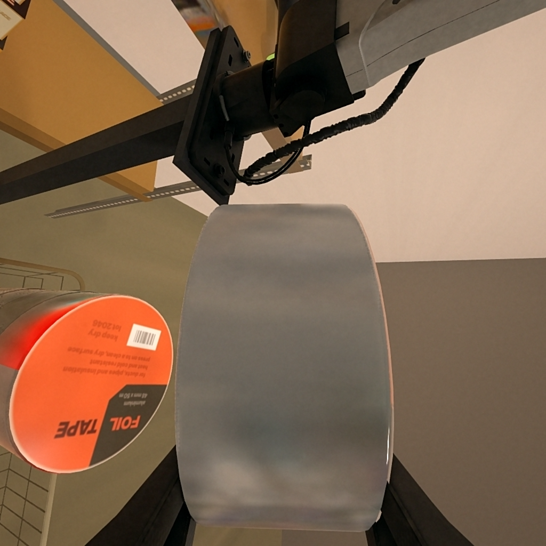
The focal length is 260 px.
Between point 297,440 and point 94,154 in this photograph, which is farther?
point 94,154

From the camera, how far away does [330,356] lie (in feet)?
0.200

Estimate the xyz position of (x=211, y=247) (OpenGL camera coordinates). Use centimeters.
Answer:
(-1.8, 0.7, -7.5)

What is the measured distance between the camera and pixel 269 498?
65mm

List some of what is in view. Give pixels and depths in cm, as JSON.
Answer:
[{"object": "silver tape roll", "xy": [310, 444], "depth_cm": 6.0}, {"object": "wire basket", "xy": [45, 527], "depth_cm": 42.8}]

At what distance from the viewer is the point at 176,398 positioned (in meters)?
0.061

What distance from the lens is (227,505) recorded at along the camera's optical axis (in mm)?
67

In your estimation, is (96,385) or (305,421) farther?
(96,385)

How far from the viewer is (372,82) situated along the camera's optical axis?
0.228 m

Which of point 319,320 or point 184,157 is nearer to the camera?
point 319,320

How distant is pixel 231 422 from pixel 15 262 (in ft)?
1.698

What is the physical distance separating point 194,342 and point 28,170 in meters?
0.639

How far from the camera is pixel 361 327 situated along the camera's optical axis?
0.063 metres

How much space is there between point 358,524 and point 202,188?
0.961ft

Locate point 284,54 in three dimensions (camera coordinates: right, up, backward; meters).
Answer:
(0.010, 0.190, -0.224)

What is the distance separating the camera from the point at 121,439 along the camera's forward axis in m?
0.213

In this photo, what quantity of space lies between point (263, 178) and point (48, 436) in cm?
26.3

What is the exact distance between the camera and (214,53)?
29.7 cm
